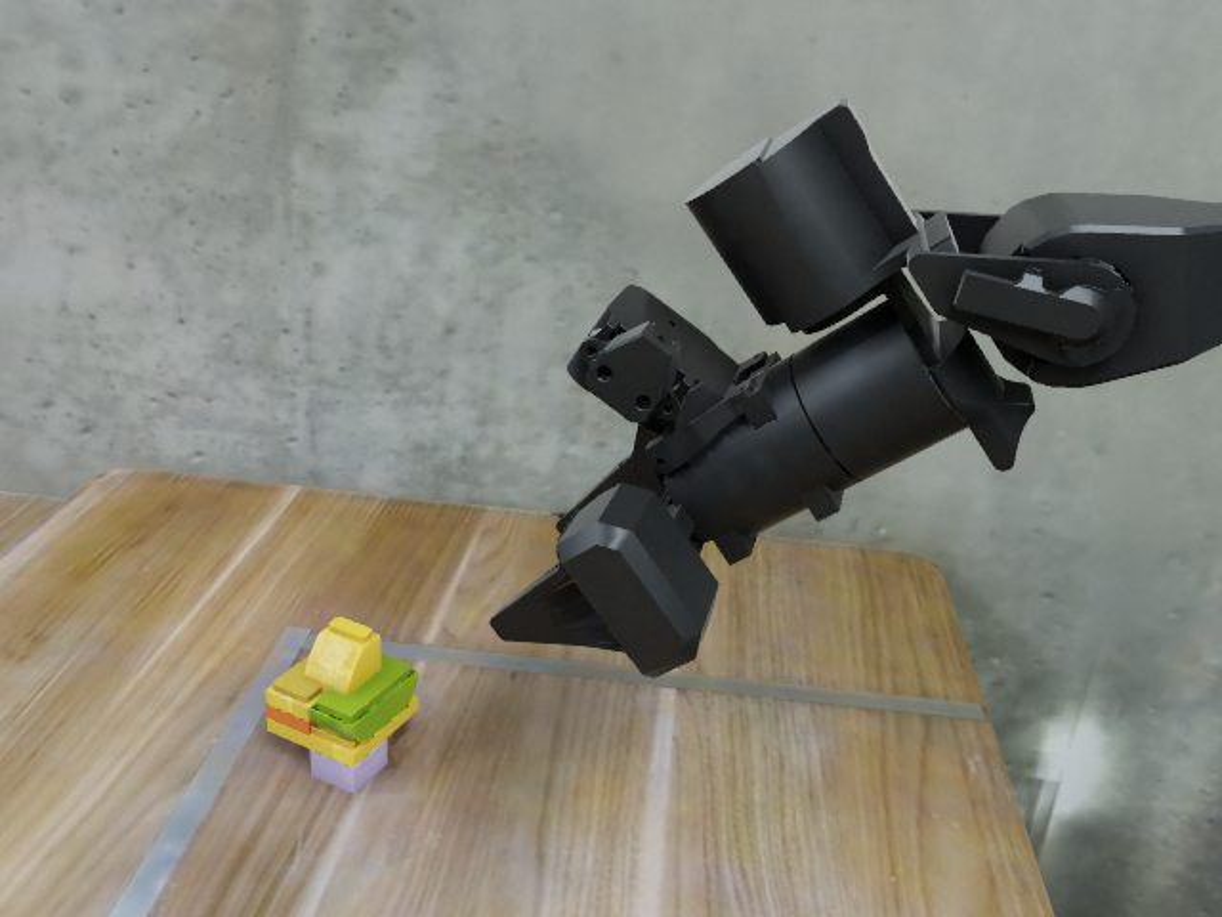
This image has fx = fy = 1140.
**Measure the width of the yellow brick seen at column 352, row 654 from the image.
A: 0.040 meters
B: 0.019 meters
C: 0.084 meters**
A

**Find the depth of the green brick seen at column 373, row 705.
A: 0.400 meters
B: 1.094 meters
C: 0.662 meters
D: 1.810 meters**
C

